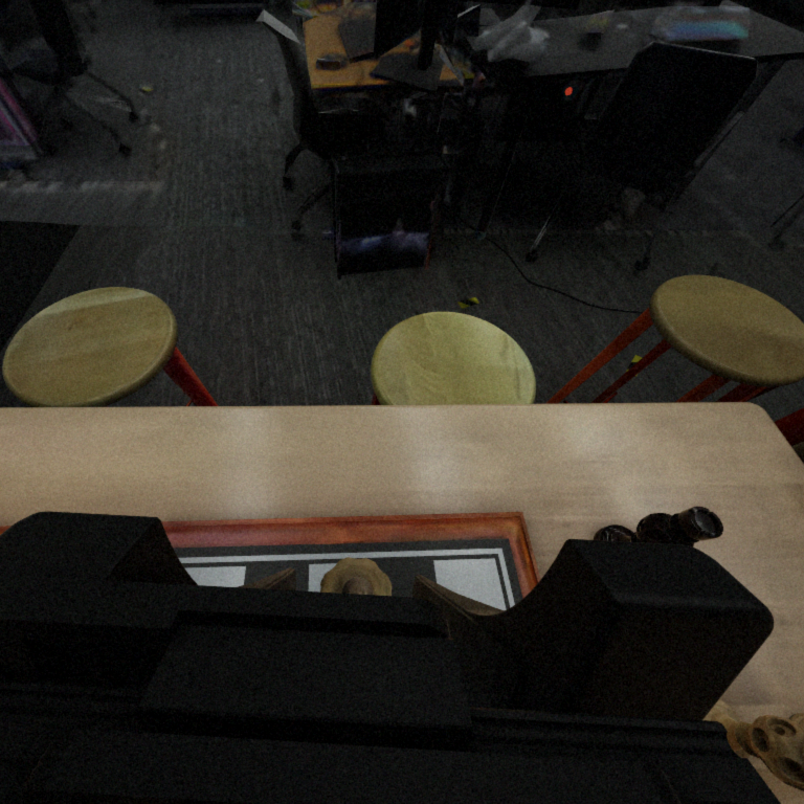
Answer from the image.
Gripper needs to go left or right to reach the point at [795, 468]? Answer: right
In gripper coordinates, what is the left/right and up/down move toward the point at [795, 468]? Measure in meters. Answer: right by 0.350 m, down by 0.034 m
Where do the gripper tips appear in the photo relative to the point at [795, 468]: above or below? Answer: below
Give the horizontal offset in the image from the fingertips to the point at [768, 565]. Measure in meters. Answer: right by 0.286 m
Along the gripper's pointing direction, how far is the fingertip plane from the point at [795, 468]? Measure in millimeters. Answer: 143 mm
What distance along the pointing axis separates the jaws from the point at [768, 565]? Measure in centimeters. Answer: 8.1 cm
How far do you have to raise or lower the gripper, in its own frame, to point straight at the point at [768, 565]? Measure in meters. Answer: down by 0.074 m
